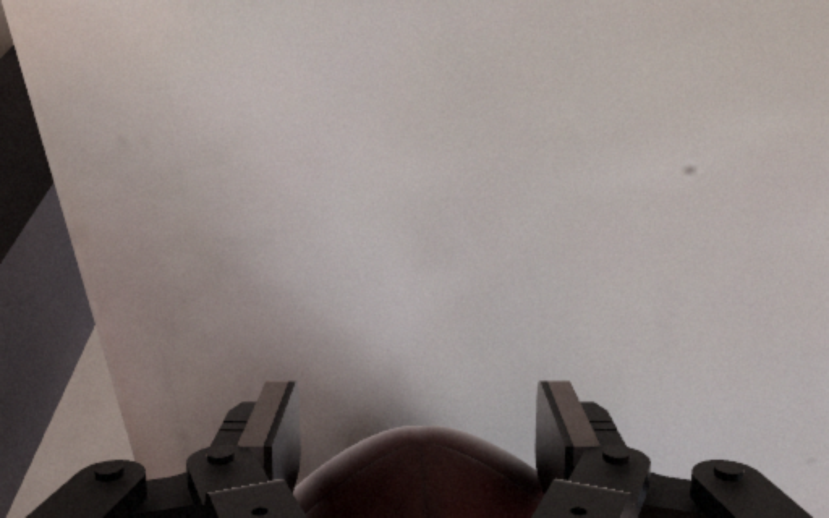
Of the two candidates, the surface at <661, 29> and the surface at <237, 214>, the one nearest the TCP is the surface at <237, 214>.
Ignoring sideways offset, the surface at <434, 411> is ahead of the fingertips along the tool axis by 62 mm.
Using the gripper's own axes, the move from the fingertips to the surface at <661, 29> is 55 mm right, 86 mm up and 21 mm forward.
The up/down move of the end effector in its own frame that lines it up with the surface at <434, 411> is 23 mm down.
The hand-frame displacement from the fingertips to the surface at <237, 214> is 46 mm left, 41 mm up and 39 mm forward.
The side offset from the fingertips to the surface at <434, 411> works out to 5 mm right.
